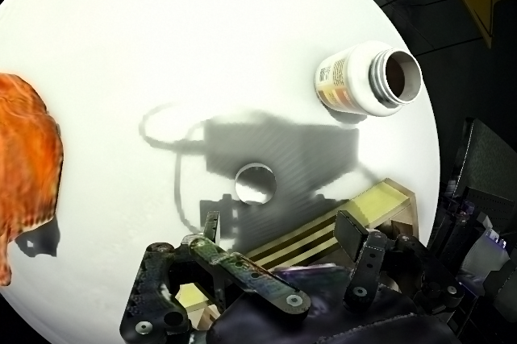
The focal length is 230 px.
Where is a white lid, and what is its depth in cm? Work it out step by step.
Location: (252, 176)
Opposite edges: (255, 162), (255, 205)
Size in pixels = 205 - 162 = 43 px
Actual size: about 4.1 cm
Depth = focal length * actual size / size in pixels = 230 * 4.1 / 43 = 21.9 cm
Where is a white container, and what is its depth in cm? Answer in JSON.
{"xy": [374, 88], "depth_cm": 12.0}
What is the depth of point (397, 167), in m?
0.225
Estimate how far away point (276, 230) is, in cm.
24.4
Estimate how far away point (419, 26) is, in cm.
101.6
